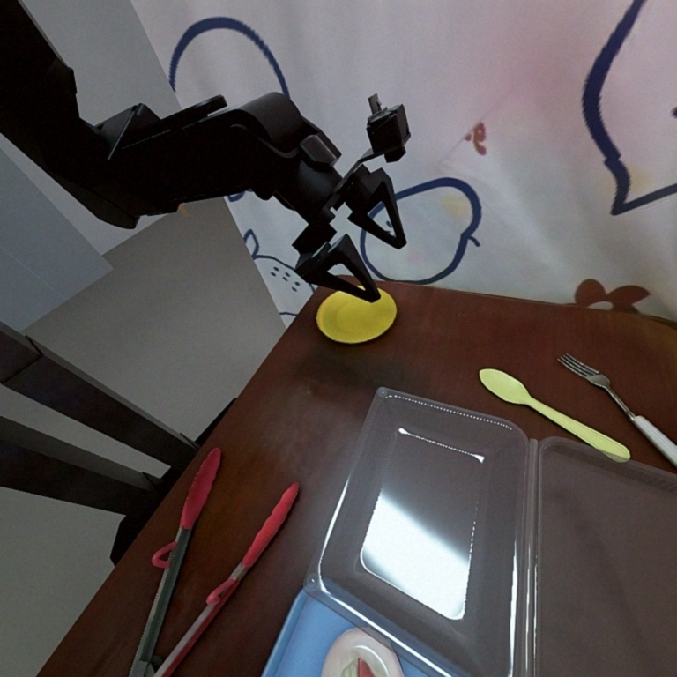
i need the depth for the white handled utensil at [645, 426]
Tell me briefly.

It's 32.0 centimetres away.

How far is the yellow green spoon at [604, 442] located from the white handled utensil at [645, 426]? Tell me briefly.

About 5.1 centimetres, straight-line.

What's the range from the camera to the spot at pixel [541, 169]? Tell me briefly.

The spot at pixel [541, 169] sits about 33.8 centimetres away.

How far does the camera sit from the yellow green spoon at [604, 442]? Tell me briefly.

I'd say 32.0 centimetres.

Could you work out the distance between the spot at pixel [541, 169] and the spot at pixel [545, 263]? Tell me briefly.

Looks like 14.1 centimetres.

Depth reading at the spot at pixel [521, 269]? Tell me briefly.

That's 44.4 centimetres.

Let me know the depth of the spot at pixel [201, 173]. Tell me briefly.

It's about 30.3 centimetres away.

